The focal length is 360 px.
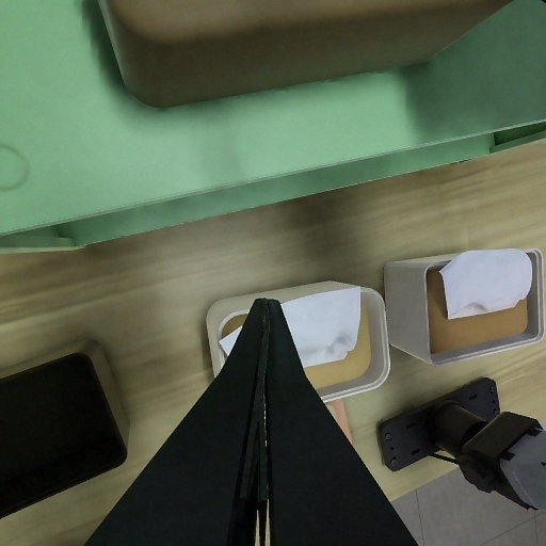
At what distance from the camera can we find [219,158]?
143 millimetres

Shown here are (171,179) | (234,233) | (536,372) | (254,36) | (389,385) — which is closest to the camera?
(254,36)

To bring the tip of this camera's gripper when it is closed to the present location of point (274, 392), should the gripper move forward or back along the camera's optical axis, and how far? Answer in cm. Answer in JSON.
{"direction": "back", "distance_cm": 3.9}

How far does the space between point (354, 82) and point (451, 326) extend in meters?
0.36

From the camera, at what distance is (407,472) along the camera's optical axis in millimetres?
524

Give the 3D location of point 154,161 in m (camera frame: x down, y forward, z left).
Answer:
(-0.042, 0.136, 0.045)

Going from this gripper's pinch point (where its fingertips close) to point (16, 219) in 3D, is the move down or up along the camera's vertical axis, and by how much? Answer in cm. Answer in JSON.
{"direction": "up", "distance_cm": 3.1}

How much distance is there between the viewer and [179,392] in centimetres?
42.0

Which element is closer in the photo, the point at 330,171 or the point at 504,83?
the point at 504,83

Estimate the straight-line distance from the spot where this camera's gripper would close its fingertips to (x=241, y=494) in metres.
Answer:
0.06

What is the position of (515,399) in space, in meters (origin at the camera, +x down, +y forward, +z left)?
(0.201, 0.576, -0.386)

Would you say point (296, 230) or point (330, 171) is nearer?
point (330, 171)

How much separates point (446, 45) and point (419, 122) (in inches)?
1.21

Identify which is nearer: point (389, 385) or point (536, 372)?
point (389, 385)

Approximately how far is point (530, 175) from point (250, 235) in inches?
17.79

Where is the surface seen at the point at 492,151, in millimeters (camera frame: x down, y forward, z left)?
(-149, 445, -269)

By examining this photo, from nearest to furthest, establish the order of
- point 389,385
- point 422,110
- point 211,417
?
point 211,417 < point 422,110 < point 389,385

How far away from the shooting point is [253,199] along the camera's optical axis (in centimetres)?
36.3

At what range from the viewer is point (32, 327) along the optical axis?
0.37 m

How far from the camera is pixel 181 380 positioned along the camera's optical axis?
1.376 feet

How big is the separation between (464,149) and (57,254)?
475mm

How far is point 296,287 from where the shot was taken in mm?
441

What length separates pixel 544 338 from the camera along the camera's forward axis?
23.08 inches

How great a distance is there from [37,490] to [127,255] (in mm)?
238

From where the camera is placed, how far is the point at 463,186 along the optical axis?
0.52 metres

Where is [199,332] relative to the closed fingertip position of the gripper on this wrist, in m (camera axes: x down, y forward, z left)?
(0.056, 0.316, 0.083)

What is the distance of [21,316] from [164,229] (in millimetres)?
167
